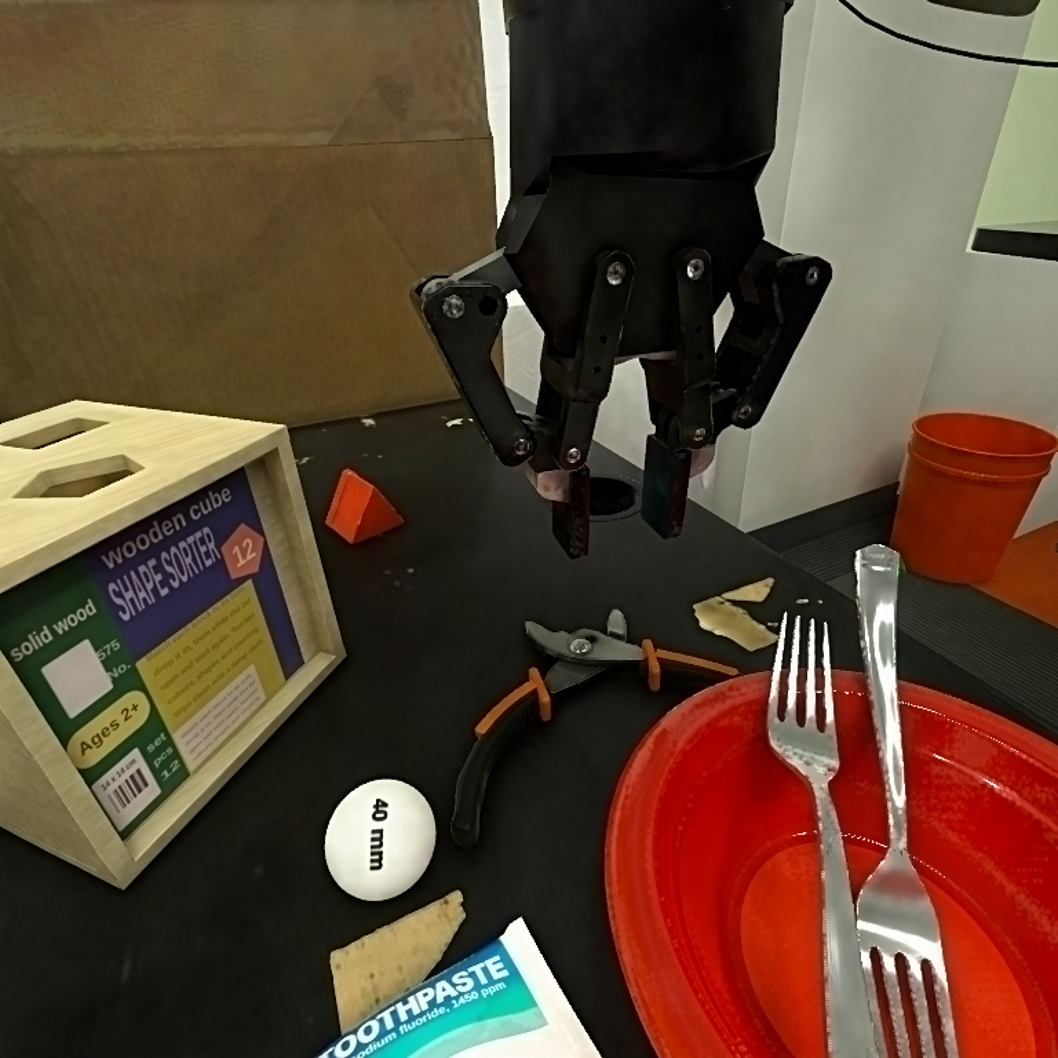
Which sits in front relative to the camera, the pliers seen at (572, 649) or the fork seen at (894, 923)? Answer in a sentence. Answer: Looking at the pliers seen at (572, 649) and the fork seen at (894, 923), what sits nearer the lens is the fork.
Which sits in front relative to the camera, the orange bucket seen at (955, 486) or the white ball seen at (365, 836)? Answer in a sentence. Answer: Looking at the orange bucket seen at (955, 486) and the white ball seen at (365, 836), what sits nearer the lens is the white ball.
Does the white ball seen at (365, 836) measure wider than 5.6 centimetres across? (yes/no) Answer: no
